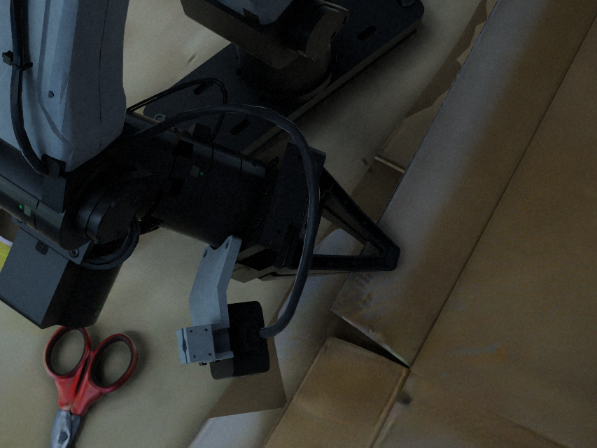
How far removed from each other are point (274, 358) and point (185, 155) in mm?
159

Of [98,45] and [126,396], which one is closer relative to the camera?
[98,45]

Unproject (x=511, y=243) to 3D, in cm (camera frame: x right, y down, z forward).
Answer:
(13.3, 1.2, 90.4)

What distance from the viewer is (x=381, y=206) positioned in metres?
0.95

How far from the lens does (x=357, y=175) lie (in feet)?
3.17

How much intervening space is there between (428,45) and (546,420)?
288 millimetres

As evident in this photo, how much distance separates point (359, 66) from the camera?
0.98 meters

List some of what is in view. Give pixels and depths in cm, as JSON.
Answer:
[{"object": "red handled scissors", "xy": [75, 383], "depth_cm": 90.9}]

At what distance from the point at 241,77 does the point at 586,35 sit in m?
0.23

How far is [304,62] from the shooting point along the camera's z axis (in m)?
0.93

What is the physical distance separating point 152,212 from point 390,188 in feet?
0.65

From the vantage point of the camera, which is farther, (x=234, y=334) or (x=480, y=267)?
(x=480, y=267)

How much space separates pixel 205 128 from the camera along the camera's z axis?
0.83 metres

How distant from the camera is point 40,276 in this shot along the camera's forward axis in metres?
0.81

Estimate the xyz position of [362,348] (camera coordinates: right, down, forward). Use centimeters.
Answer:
(3.9, 7.6, 88.6)

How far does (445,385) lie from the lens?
0.87 meters

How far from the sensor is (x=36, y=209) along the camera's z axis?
73.5 cm

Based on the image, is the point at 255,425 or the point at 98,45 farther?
the point at 255,425
